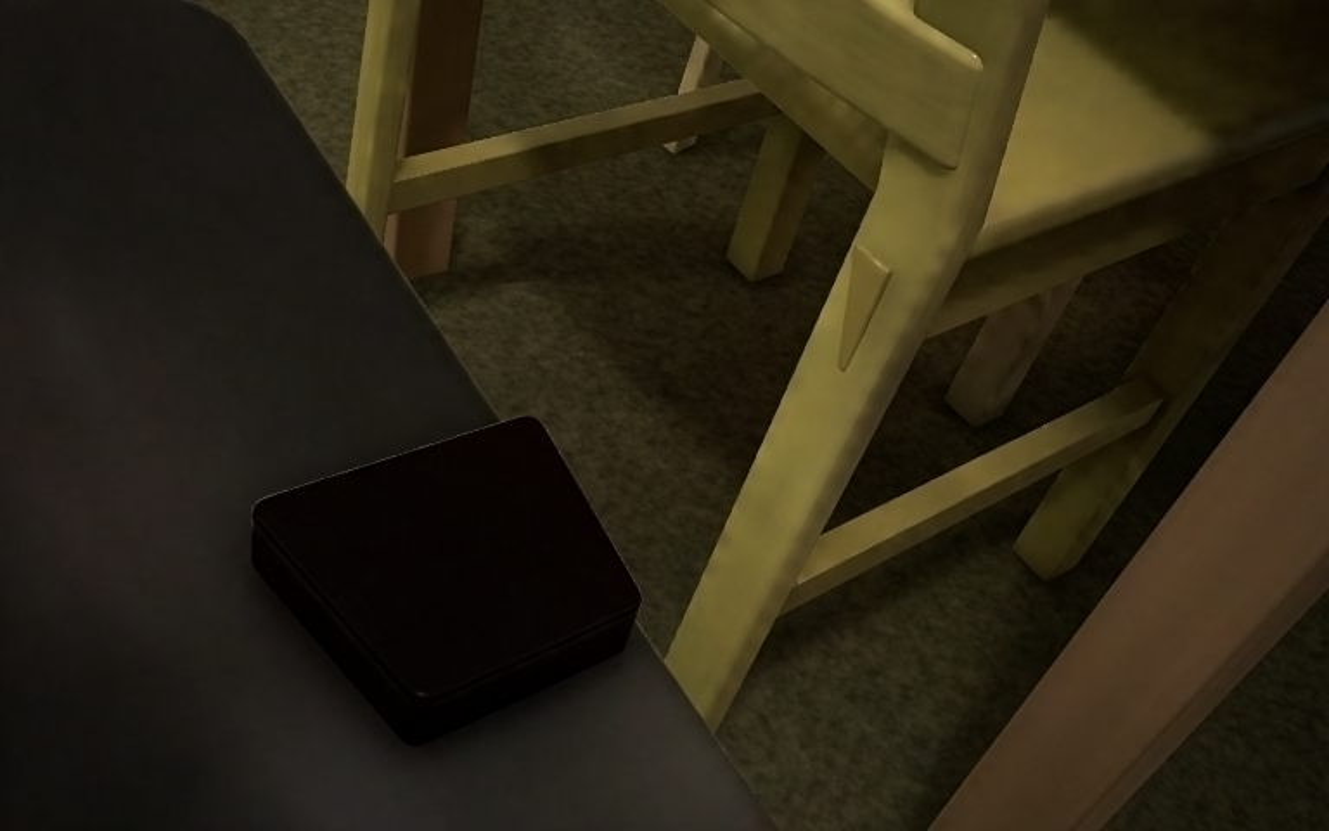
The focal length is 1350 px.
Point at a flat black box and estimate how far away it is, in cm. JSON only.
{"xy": [410, 547], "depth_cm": 32.3}
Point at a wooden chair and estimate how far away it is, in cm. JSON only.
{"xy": [963, 103], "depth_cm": 44.7}
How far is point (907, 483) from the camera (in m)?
1.048
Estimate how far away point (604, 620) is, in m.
0.321
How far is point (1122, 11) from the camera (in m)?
0.659
